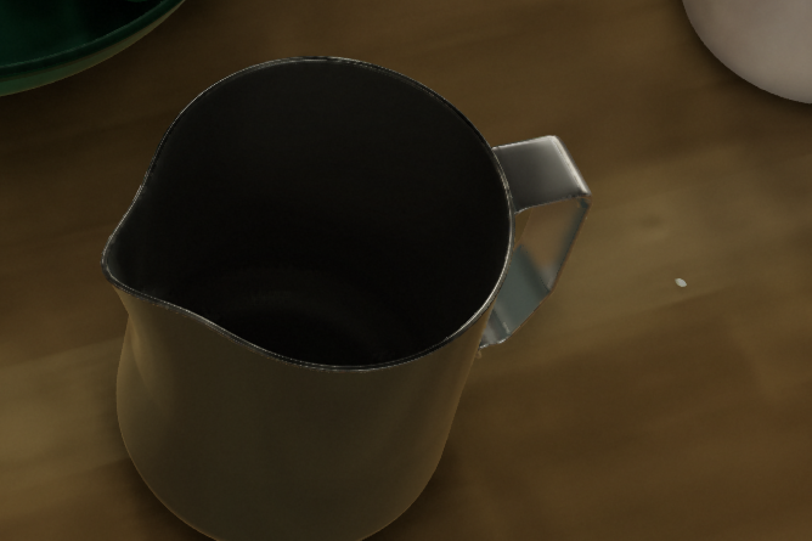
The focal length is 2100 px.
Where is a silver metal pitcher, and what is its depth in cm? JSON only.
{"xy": [325, 409], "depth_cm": 37.0}
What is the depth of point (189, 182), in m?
0.409
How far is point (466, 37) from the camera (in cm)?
50.9
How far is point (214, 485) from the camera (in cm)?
40.4
